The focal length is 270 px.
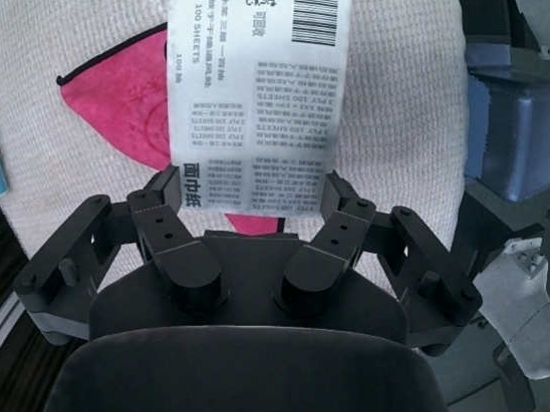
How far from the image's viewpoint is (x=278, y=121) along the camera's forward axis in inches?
4.88

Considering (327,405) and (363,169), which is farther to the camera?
(363,169)

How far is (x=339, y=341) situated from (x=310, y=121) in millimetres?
112

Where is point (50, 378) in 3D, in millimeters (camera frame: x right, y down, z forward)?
(-569, 472, 431)

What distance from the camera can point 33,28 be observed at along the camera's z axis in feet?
0.576

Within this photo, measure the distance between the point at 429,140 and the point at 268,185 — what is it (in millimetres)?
253

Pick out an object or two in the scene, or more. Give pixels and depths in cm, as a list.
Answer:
- tissue pack (275, 101): 11.9 cm

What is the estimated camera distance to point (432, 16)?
216mm

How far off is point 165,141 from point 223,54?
0.146 m

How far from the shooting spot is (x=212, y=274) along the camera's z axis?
0.187ft

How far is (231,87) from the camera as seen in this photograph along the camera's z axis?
4.52 inches

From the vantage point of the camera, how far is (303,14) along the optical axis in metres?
0.099

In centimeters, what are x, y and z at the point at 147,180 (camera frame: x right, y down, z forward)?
(-14.8, -2.8, 28.7)

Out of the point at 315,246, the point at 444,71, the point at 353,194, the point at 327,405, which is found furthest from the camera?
the point at 444,71

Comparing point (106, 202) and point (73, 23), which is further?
point (73, 23)

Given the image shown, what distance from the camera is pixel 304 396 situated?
2.0 centimetres

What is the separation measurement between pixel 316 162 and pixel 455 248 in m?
0.491

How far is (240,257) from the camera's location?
0.076 metres
